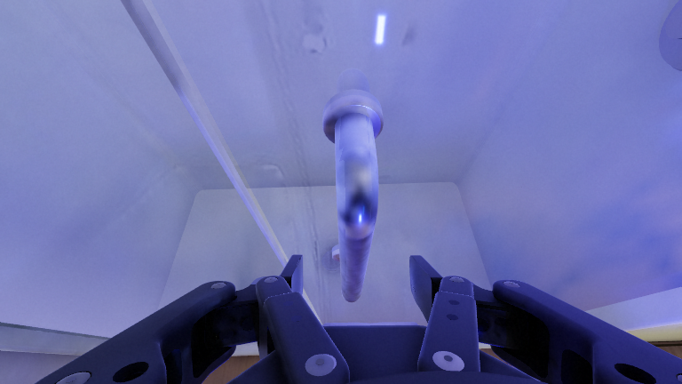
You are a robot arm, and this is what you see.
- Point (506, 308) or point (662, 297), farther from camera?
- point (662, 297)
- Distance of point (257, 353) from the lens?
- roughly 1061 mm
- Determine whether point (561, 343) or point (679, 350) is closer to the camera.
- point (561, 343)
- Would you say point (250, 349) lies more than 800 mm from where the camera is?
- yes
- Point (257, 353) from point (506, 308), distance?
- roughly 1205 mm
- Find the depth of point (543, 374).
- roughly 85 mm
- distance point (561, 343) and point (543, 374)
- roughly 17 mm
